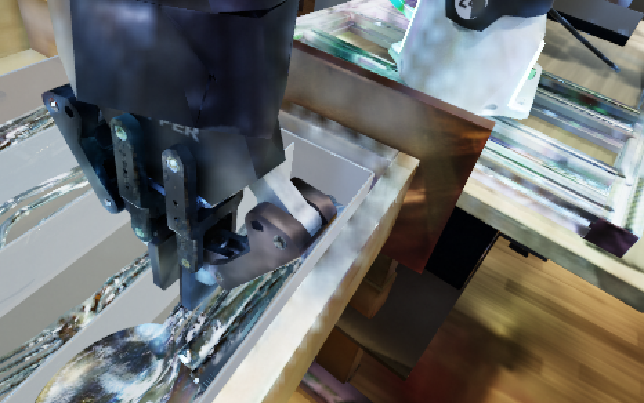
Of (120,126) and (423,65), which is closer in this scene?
(120,126)

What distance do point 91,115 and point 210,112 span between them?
84 mm

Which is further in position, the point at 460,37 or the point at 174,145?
the point at 460,37

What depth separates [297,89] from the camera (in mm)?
357

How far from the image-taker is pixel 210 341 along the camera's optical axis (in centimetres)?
24.6

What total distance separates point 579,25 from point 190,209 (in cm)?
104.0

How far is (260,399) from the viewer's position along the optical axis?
0.19 meters

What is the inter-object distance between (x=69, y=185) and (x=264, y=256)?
9.18 inches

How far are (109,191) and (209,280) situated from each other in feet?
0.20

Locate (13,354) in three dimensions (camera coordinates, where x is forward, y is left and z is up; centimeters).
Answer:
(23.6, 16.1, -7.9)

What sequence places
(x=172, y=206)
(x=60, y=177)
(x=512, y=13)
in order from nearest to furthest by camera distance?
(x=172, y=206), (x=60, y=177), (x=512, y=13)

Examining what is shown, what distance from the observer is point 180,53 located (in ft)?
0.38

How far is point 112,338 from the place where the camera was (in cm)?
23.1

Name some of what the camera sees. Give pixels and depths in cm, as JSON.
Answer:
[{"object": "open drawer", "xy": [438, 156], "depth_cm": 32.8}, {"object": "spoon", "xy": [130, 360], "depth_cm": 22.9}, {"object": "utensil", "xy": [198, 345], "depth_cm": 24.1}]

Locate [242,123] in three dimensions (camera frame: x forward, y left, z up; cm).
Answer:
(13.6, 2.4, 2.4)

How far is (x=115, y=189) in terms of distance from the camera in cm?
20.0

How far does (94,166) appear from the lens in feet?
0.64

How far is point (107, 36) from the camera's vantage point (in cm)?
11.2
